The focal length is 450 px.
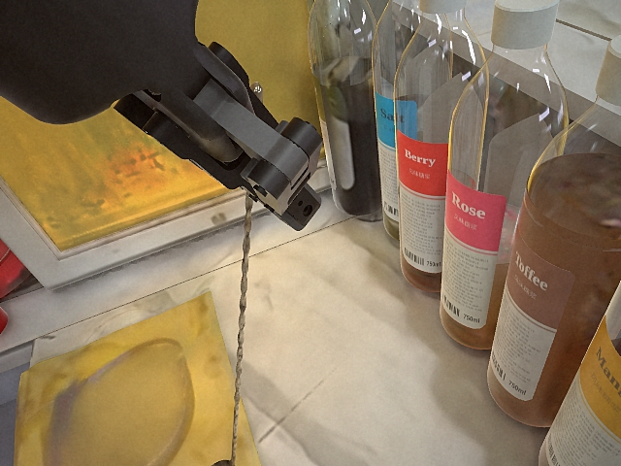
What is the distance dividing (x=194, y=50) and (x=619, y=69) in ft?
0.545

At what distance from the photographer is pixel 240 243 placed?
56.5 centimetres

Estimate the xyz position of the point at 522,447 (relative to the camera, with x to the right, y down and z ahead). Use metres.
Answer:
(0.163, 0.164, 0.346)

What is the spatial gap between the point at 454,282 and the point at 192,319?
278 mm

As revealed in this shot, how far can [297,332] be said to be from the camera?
0.455 m

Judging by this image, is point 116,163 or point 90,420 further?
point 116,163

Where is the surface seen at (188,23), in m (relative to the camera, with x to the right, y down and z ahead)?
(-0.033, -0.057, 0.123)

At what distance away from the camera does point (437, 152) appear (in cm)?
34.1

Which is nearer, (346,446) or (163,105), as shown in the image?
(163,105)

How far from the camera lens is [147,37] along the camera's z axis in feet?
0.383

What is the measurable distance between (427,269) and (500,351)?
0.399ft

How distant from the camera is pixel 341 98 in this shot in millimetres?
451

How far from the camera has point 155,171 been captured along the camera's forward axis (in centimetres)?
50.3

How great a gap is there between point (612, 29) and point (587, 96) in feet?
0.331

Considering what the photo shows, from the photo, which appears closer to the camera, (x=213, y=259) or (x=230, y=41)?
(x=230, y=41)

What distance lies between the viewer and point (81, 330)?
0.505 meters

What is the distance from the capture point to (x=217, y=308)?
0.495 meters
